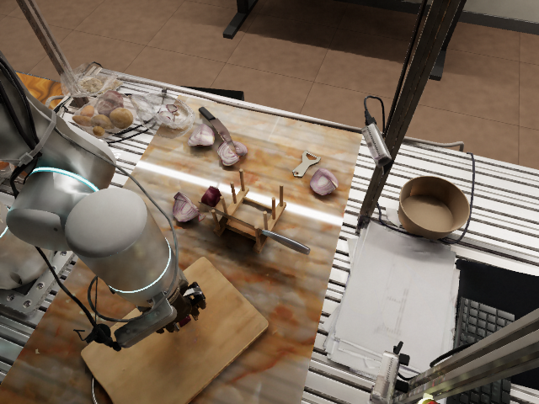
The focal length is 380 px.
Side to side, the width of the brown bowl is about 0.166 m.
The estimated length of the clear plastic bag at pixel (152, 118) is 0.203 m.
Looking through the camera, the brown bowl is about 0.993 m away.
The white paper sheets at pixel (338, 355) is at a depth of 0.803 m.
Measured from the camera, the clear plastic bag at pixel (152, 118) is 1.123 m away.
